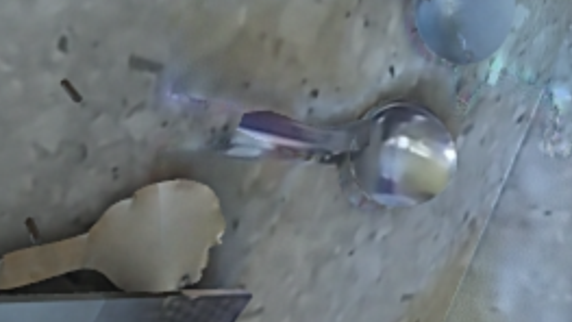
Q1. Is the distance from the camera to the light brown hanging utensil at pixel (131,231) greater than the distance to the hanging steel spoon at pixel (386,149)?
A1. No

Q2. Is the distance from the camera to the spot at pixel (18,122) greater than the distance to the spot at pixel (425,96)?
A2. No

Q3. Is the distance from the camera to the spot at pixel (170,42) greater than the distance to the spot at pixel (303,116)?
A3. No

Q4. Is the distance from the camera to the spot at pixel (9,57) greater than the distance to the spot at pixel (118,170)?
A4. No

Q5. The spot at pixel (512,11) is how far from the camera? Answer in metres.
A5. 0.405

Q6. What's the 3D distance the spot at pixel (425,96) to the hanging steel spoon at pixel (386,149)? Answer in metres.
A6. 0.041

